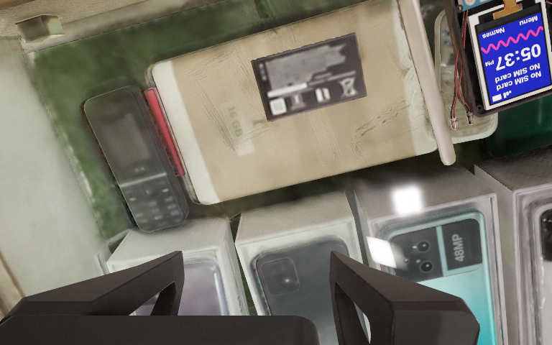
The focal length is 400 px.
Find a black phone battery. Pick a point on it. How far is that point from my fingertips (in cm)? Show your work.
Where the fingertips would meet: pixel (256, 265), depth: about 16.9 cm
Black phone battery: pixel (314, 82), depth: about 20.4 cm
Ahead = object depth - fingertip depth = 20.4 - 16.9 = 3.5 cm
Right of the fingertips: about 2.8 cm
Down from the fingertips: about -8.5 cm
Straight-line distance = sqrt(ahead^2 + right^2 + down^2) = sqrt(3.5^2 + 2.8^2 + (-8.5)^2) = 9.6 cm
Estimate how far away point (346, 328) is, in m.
0.144
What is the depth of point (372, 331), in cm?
10.5
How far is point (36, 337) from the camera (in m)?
0.084
